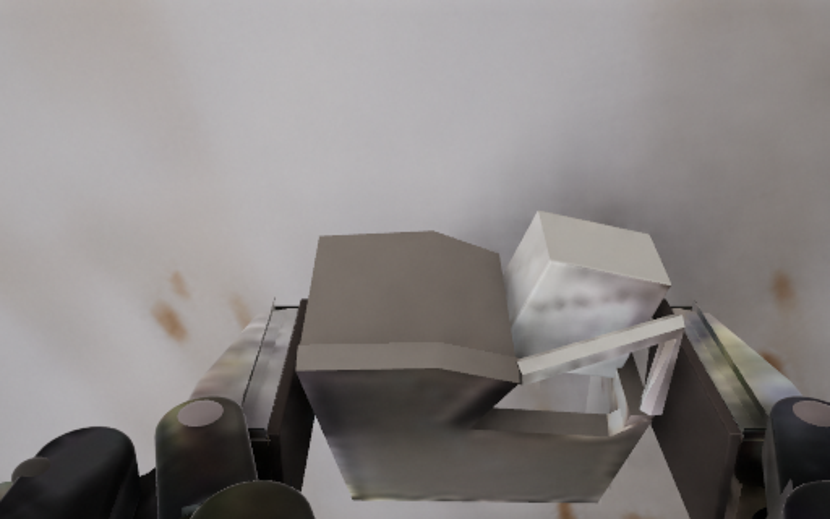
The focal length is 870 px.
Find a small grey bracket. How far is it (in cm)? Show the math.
Location: (402, 370)
Edges: (297, 356), (677, 356)
Span in pixels = 677 − 297 = 380 px
True span ≈ 5.2 cm
Depth = focal length × true span ÷ span in pixels = 870 × 5.2 ÷ 380 = 11.9 cm
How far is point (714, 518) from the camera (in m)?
0.108
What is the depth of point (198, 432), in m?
0.095
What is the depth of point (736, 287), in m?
0.192
